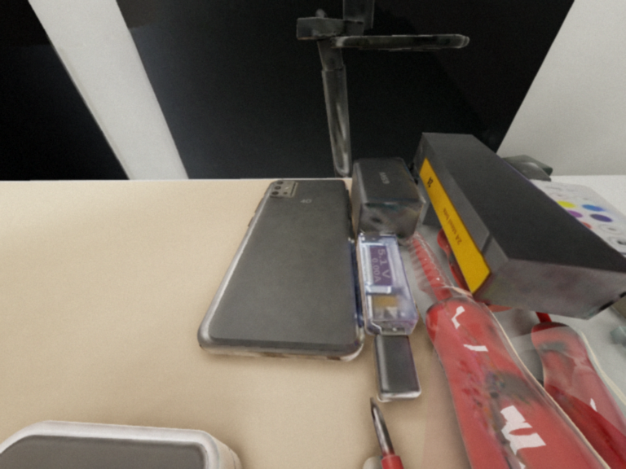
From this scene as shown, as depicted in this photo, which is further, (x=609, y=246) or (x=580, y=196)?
(x=580, y=196)

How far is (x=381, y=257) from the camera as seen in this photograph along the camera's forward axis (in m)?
0.12

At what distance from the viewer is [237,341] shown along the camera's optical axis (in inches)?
3.76

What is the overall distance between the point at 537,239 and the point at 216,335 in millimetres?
132

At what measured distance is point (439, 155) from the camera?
0.14 meters

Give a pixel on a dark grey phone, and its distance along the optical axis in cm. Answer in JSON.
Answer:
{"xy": [283, 247], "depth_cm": 14.0}

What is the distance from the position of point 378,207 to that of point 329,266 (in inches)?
1.82

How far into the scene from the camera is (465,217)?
0.10 m

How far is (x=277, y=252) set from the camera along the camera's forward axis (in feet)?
0.45

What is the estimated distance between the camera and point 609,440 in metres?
0.06

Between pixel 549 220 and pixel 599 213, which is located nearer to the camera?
pixel 549 220

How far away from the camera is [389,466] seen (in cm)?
6.3

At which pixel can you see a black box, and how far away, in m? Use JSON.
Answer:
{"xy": [520, 255], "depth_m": 0.075}

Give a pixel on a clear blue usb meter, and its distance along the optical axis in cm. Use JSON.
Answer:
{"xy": [395, 300], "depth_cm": 10.4}

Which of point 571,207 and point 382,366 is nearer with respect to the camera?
point 382,366

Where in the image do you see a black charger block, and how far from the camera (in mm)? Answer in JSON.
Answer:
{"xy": [378, 180], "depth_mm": 149}

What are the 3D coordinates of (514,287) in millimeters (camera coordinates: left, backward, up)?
(-73, -80, -19)

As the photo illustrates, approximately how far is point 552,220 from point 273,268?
127mm

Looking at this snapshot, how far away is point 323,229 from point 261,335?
0.08m

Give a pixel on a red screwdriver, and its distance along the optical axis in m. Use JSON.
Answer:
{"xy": [505, 423], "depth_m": 0.060}

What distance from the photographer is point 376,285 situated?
0.11 meters

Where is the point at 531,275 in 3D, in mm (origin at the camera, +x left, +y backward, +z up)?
(-74, -75, -14)
